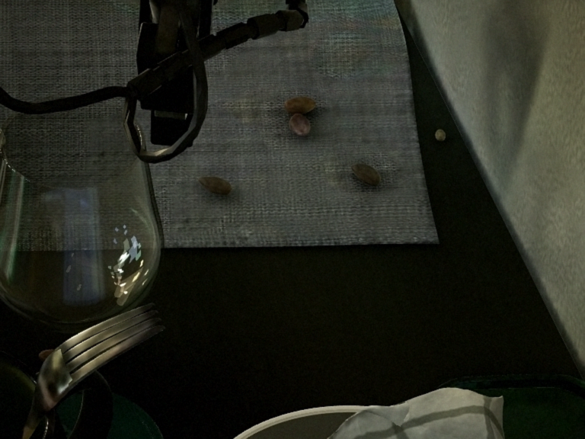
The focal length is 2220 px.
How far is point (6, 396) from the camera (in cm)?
97.2
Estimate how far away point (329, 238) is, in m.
1.164
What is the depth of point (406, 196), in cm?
119.3
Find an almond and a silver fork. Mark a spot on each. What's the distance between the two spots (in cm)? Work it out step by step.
Almond: at (209, 183), depth ≈ 117.8 cm
Silver fork: at (79, 347), depth ≈ 91.6 cm
Difference across the image ≈ 8.4 cm
Depth difference = 117.8 − 91.6 = 26.2 cm
Straight-line distance = √(difference across the image² + depth difference²) = √(8.4² + 26.2²) = 27.5 cm
